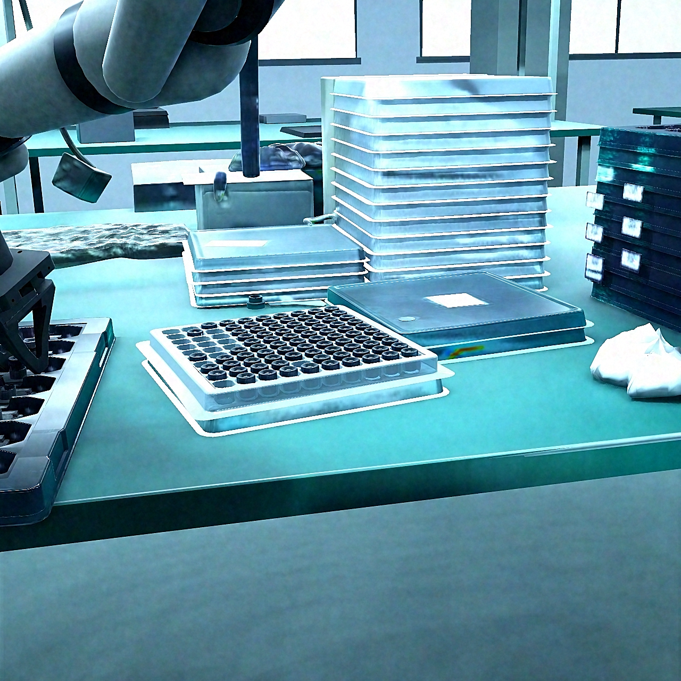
In this image, the depth of the white crumpled cloth near (638,359) is roughly 2.5 ft.
The vector from point (476,292) to the white crumpled cloth near (638,359) has a length of 0.8 ft.
The segment joining point (408,625) and point (58,642) has a length of 2.1 ft.
The depth of point (408,625) is 5.7 ft.
Point (225,59) and point (581,198) sit about 4.8 ft from each other.
Depth-wise, point (480,563) exceeds point (179,280) by 2.5 ft.
Depth-wise, of point (581,198) and point (225,59), the nearer is point (225,59).
